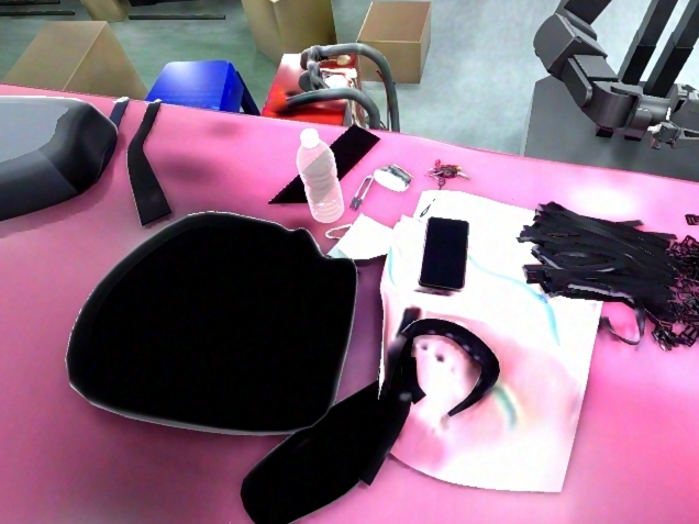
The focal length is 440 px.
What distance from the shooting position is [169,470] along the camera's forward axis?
2.290 feet

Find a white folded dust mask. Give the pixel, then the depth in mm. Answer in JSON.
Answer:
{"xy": [369, 241], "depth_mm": 851}

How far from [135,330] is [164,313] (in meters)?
0.052

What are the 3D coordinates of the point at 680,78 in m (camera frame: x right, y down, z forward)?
(1.527, -0.846, 2.041)

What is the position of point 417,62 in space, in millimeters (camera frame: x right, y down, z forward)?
(326, -966, 2135)

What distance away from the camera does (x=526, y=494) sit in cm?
62.4

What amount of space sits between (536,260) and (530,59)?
72.54 inches

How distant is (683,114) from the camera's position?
75.4 centimetres

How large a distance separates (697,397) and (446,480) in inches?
15.68

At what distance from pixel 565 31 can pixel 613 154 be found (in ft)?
2.504

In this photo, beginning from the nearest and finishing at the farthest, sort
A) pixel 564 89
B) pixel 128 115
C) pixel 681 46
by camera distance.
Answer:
1. pixel 128 115
2. pixel 681 46
3. pixel 564 89

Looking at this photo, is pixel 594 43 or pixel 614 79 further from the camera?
pixel 594 43

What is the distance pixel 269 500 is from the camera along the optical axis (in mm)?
624

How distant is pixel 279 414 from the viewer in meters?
0.637

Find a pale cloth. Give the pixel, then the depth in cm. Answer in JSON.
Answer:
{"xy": [546, 410], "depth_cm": 66.6}

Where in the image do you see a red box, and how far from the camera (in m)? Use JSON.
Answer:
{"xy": [306, 90], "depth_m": 1.384}

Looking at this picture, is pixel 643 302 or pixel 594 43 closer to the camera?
pixel 643 302

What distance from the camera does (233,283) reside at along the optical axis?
0.773 metres

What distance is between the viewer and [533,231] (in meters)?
0.837

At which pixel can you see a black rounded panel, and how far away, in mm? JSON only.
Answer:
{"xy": [162, 357], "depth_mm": 714}

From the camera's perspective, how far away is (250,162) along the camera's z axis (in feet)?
3.431
